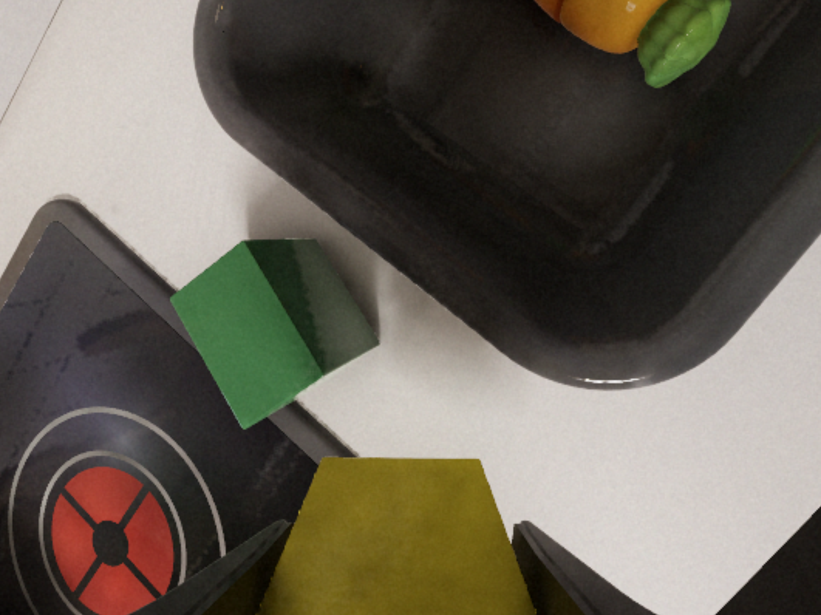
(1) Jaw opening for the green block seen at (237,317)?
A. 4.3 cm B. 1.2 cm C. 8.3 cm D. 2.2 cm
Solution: A
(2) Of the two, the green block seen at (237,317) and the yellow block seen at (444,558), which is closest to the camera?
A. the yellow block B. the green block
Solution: A
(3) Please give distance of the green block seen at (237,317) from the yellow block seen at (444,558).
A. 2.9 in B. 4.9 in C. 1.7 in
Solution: A
